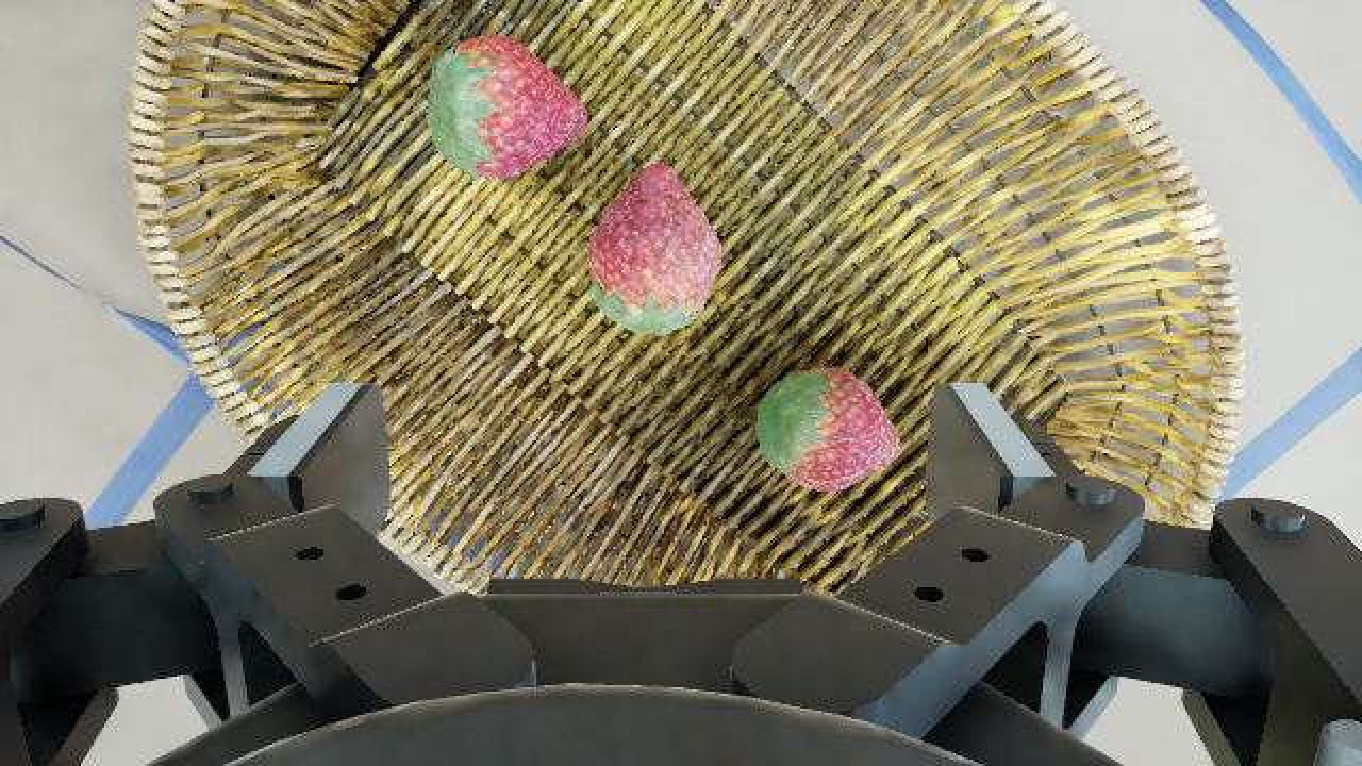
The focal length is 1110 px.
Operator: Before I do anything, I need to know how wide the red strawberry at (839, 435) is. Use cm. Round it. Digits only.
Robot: 3
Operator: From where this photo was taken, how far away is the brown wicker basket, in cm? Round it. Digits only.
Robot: 28
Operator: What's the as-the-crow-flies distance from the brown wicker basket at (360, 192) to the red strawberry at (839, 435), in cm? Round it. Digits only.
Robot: 13
